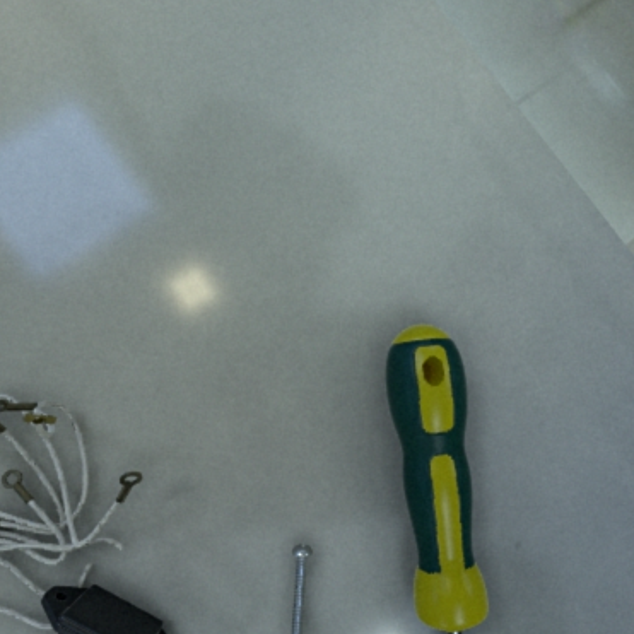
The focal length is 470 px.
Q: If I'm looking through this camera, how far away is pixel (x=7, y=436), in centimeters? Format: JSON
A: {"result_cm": 18.2}
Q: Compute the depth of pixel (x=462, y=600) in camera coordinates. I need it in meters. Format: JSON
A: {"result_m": 0.146}
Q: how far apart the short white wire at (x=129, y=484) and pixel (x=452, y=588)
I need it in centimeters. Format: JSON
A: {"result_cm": 11.5}
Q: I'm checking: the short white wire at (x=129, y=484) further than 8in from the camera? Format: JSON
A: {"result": false}
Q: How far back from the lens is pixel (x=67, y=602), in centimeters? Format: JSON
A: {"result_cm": 16.2}
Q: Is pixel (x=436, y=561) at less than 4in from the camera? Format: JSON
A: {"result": false}
